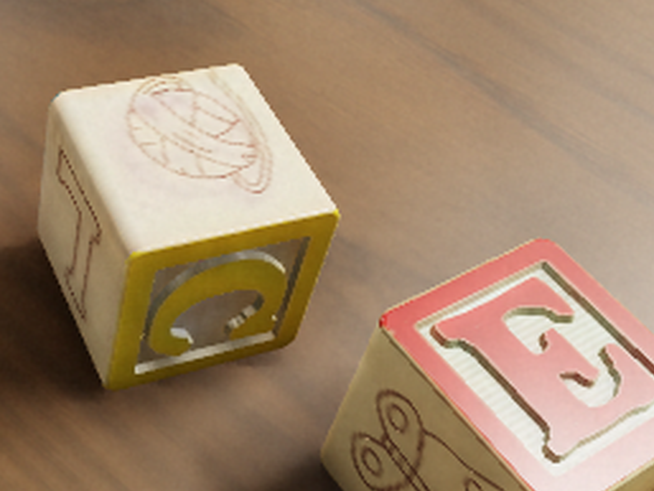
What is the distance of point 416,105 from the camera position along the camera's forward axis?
213 mm

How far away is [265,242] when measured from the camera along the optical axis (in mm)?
146

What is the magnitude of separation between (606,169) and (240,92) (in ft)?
0.269

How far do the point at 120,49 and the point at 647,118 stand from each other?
0.099 m

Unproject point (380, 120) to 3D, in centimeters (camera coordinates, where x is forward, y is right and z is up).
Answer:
(20.8, 0.9, 2.2)

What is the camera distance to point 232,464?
0.504ft

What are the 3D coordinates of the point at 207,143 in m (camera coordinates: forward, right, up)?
(0.150, -0.016, 0.013)

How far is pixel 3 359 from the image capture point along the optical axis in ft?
0.508

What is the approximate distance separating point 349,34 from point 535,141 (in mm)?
40

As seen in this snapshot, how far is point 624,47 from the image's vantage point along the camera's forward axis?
24.2 centimetres

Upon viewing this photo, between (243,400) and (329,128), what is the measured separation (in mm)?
61

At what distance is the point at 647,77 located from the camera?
0.236m

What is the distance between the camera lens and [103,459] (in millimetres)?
149

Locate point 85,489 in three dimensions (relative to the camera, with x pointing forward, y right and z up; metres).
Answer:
(0.145, -0.030, -0.031)

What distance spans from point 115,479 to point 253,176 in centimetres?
4.2

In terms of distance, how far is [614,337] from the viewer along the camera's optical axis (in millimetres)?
145

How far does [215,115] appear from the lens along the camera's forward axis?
154mm
